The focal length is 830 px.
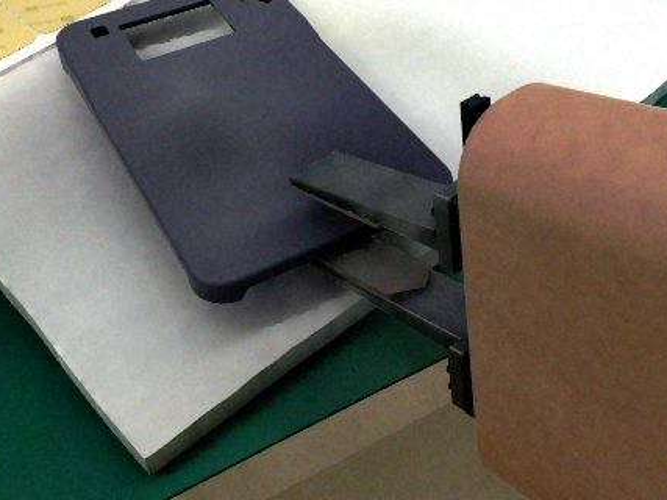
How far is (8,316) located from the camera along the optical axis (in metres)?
0.36

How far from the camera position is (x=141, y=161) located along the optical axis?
14.28 inches

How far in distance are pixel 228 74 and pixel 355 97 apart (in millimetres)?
65

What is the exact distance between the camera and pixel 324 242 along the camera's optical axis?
0.33m

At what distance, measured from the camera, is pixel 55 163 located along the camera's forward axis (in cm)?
39.2

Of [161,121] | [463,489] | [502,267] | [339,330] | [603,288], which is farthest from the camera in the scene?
[463,489]

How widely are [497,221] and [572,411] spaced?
0.06 metres

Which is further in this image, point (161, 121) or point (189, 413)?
point (161, 121)

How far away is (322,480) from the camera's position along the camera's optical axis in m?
1.07

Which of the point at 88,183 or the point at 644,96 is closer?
the point at 88,183

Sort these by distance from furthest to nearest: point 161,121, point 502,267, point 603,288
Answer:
point 161,121 > point 502,267 > point 603,288

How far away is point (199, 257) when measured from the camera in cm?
32.4

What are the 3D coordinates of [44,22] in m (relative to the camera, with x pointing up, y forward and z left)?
(0.124, 0.451, 0.158)

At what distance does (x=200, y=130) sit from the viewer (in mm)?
377

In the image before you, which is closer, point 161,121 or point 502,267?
point 502,267

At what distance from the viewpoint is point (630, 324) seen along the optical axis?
203 millimetres

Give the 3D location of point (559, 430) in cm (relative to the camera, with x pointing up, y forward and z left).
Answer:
(-5.3, 24.5, -6.7)

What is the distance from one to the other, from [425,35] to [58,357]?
263 millimetres

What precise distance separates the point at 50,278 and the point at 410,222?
16.5 cm

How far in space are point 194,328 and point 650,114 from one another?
7.90 inches

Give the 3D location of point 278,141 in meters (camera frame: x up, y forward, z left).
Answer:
(0.049, 0.371, 0.025)

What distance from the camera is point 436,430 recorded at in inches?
44.11

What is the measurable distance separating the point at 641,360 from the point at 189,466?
182 millimetres
